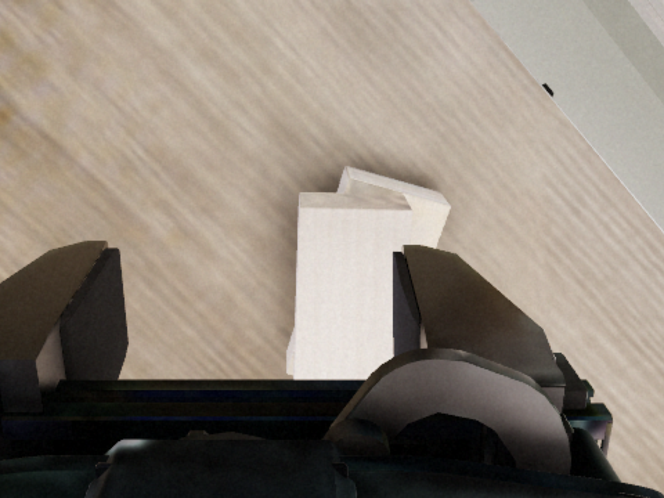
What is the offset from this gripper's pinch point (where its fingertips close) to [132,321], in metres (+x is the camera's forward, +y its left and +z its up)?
(0.079, 0.047, -0.012)

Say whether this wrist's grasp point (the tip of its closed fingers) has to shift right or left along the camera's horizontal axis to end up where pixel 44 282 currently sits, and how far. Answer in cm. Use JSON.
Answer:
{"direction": "left", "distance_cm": 3.2}

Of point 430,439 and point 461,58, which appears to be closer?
point 430,439

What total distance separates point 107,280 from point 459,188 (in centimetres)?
11.7

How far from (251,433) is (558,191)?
14.6cm

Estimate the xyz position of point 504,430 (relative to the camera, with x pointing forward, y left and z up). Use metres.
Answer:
(0.089, -0.021, -0.022)

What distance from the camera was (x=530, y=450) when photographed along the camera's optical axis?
0.090m

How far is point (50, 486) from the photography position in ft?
0.257

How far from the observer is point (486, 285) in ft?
0.398

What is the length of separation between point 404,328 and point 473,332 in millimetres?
17

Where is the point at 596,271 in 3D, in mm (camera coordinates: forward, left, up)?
(224, -80, -7)

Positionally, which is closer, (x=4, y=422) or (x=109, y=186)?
(x=4, y=422)

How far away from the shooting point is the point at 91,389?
10.2 centimetres

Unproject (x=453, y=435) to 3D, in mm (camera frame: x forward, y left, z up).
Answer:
(99, -16, -25)

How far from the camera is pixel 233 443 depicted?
81 millimetres

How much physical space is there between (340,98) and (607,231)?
8.9cm

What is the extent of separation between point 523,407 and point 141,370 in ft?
0.537

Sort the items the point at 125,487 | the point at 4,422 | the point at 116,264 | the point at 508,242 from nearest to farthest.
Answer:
the point at 125,487
the point at 4,422
the point at 116,264
the point at 508,242

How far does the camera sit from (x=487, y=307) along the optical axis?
11.3 centimetres

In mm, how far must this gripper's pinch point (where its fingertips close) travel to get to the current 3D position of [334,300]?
50

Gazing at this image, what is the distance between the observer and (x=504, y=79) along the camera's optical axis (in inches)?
8.02

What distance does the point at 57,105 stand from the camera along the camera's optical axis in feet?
0.654

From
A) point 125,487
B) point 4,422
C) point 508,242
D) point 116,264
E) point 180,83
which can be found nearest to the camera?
point 125,487

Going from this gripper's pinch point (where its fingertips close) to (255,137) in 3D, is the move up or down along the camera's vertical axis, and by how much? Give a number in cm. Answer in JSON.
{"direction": "up", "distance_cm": 4.1}

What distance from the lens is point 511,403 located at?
0.286 feet

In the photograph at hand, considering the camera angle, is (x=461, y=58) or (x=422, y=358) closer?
(x=422, y=358)
